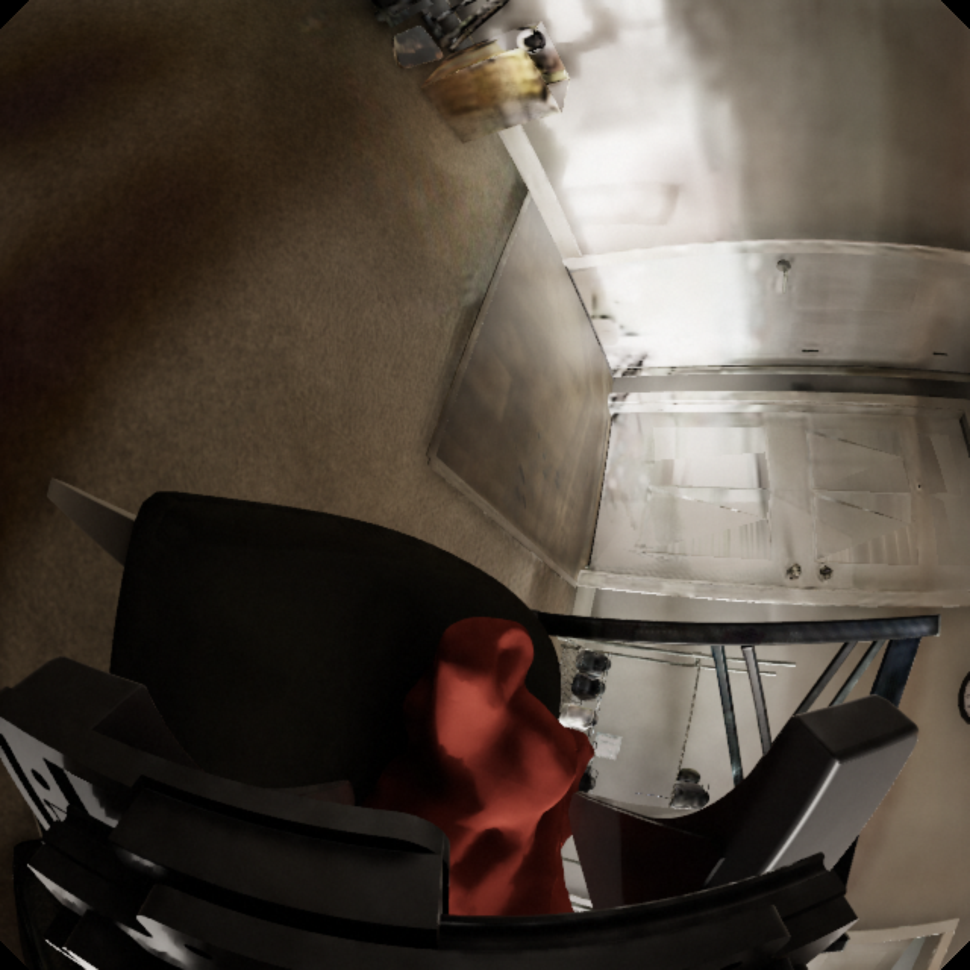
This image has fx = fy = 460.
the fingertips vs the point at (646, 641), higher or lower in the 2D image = lower
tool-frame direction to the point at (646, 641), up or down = down
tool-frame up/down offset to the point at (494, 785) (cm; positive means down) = 3.6
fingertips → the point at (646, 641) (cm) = 36.7
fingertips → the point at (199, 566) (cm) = 11.8
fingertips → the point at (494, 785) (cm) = 5.5
